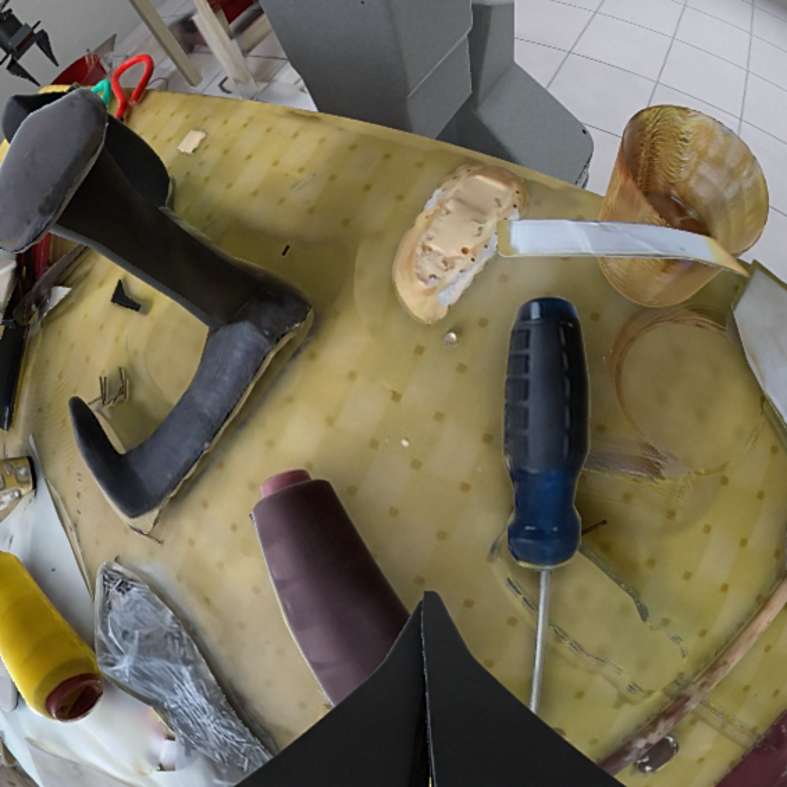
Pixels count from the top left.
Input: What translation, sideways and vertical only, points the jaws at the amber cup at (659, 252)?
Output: right by 73 mm, then up by 87 mm
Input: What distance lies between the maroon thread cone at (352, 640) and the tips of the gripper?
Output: approximately 75 mm
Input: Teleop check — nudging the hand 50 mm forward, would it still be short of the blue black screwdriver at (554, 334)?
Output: yes
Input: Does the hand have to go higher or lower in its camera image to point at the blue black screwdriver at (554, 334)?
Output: up
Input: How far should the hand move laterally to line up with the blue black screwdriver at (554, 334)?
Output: right by 50 mm
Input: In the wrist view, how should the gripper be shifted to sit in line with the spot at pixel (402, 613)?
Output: left by 13 mm, then down by 58 mm
